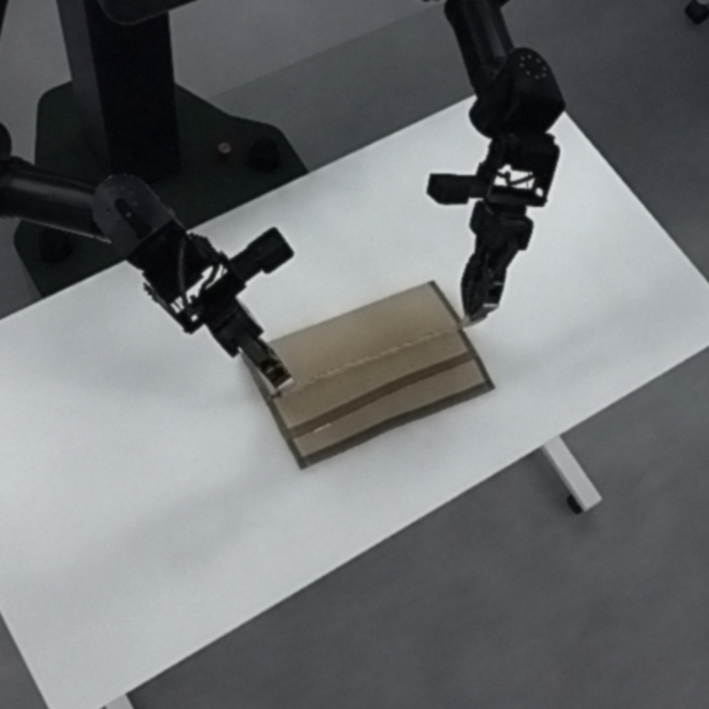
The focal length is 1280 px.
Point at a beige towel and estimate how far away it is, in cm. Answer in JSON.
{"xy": [400, 336], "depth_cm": 196.2}
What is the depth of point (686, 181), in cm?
316.0
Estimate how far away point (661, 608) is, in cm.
263.8
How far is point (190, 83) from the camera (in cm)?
315.3
